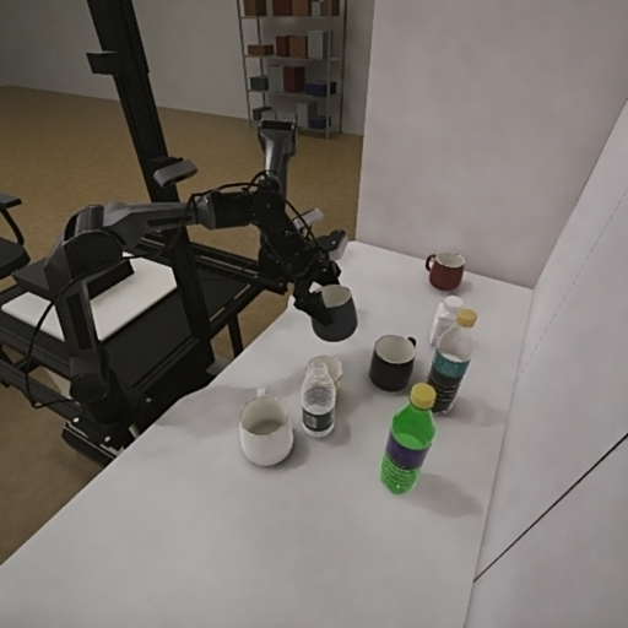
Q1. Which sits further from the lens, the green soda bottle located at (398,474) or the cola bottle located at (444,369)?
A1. cola bottle

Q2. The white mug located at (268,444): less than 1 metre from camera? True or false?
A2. true

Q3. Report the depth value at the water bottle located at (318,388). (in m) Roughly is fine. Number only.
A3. 0.59

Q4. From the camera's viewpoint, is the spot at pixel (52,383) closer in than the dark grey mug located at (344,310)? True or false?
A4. false

